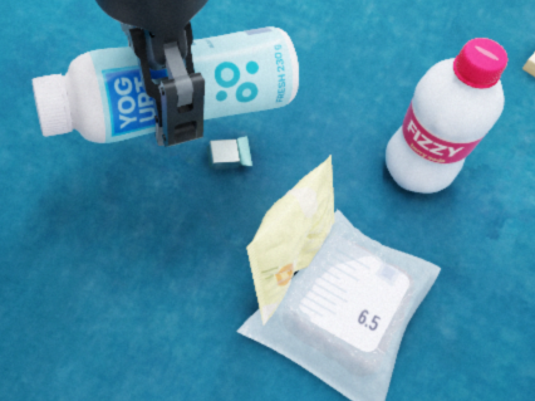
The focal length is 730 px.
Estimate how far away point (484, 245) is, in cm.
59.1
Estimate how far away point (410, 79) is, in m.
0.678
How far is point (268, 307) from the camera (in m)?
0.506
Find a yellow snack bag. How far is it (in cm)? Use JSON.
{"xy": [294, 228], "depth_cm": 49.1}
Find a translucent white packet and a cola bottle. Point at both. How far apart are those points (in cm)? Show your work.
Translucent white packet: at (344, 303), depth ≈ 52.1 cm
Cola bottle: at (464, 116), depth ≈ 51.5 cm
Difference in the image plane ≈ 15.7 cm
Depth difference = 52.1 − 51.5 = 0.6 cm
Straight-line distance = √(difference in the image plane² + depth difference²) = √(15.7² + 0.6²) = 15.7 cm
